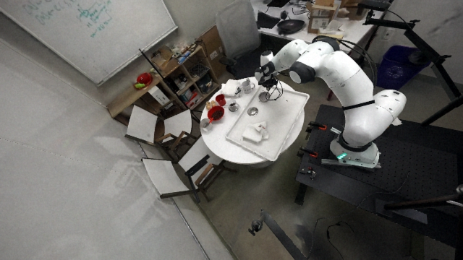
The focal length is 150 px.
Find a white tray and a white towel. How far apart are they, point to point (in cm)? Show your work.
White tray: at (289, 107), depth ≈ 123.3 cm
White towel: at (258, 135), depth ≈ 112.9 cm
Gap in the image plane ≈ 34.9 cm
Depth gap = 123.3 - 112.9 = 10.4 cm
Straight-line distance = √(gap in the image plane² + depth gap²) = √(34.9² + 10.4²) = 36.4 cm
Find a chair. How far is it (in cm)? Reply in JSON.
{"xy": [163, 176], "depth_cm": 133.6}
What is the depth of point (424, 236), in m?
1.132
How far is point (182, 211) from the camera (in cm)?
128.8
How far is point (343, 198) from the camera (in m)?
0.786
